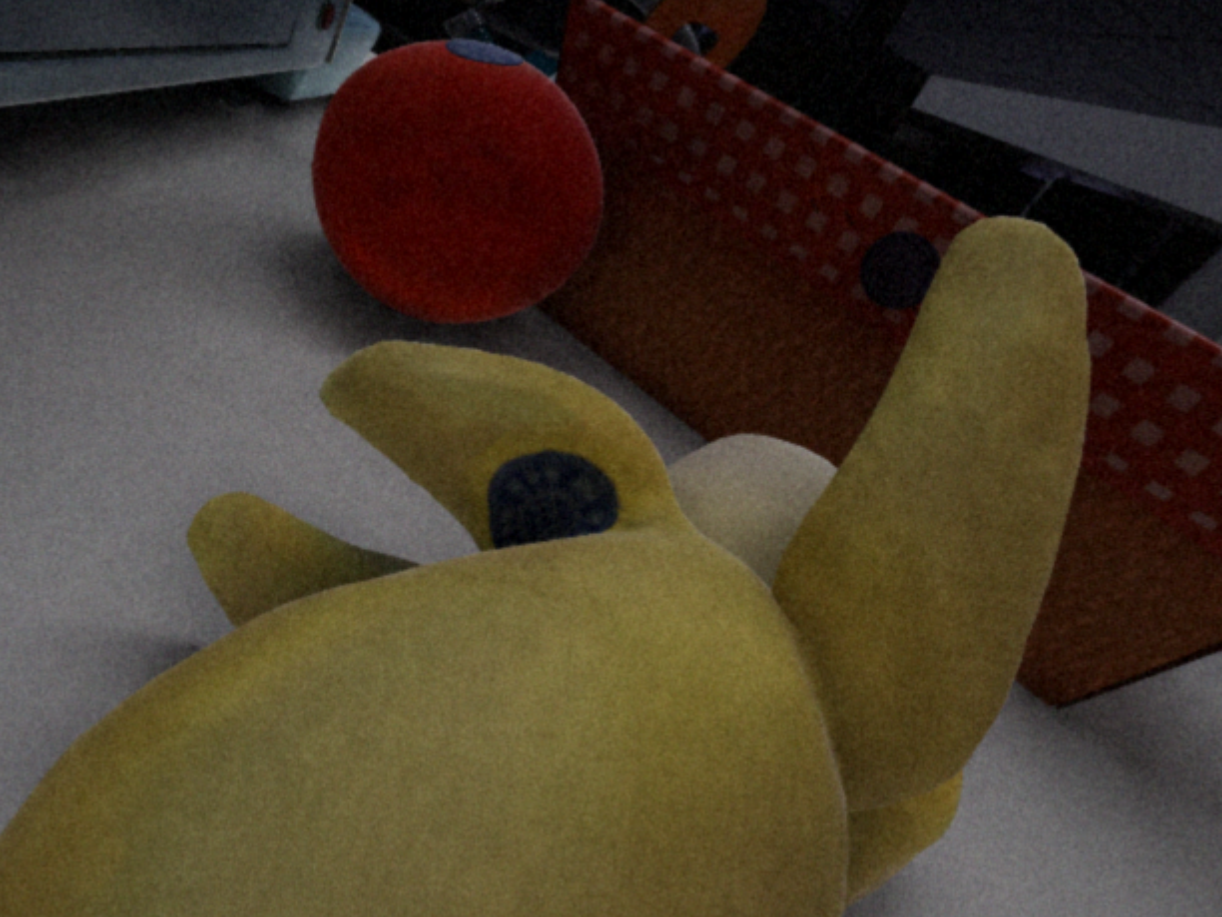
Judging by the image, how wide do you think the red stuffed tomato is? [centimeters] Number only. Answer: 7.7
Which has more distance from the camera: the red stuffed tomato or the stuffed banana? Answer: red stuffed tomato
